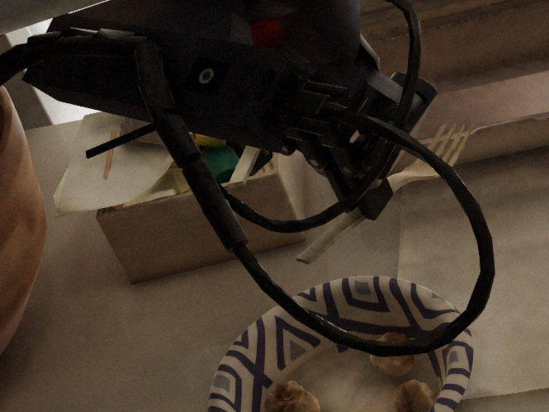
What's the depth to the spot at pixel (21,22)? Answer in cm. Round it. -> 41
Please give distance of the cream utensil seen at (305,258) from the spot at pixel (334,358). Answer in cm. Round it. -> 11
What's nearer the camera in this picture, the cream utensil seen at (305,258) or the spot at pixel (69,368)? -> cream utensil seen at (305,258)
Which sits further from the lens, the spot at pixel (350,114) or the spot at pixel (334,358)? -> spot at pixel (334,358)
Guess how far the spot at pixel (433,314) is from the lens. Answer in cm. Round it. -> 66
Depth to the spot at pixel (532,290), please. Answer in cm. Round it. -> 70
